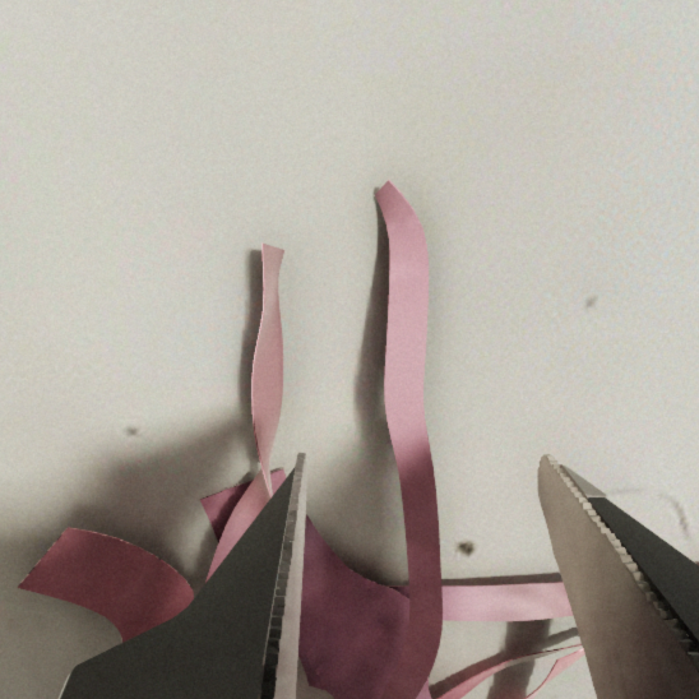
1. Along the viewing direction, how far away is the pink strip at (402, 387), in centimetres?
10.0 centimetres
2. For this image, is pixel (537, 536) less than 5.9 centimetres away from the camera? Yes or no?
No
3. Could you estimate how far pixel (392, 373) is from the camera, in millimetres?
100 millimetres
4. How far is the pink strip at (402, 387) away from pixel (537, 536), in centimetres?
5.3 centimetres
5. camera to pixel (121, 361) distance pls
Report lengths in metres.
0.109 metres
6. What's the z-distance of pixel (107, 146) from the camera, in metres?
0.093 metres
